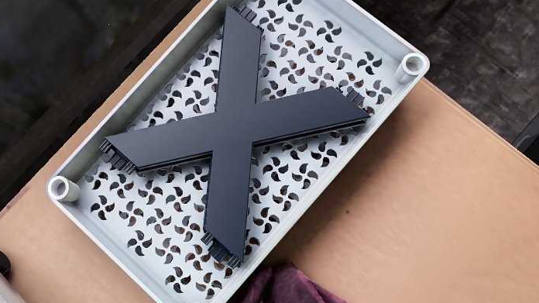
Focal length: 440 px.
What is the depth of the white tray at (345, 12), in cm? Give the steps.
True size ≈ 17.6 cm
Edge pixels: (156, 62), (314, 200)
Size in the image = √((314 - 156)² + (200 - 62)²) = 210 px
Distance from the camera = focal length × true size / size in the image = 440 × 17.6 / 210 = 36.9 cm
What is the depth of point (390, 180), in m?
0.392
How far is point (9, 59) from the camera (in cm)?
54.5
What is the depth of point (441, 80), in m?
1.253
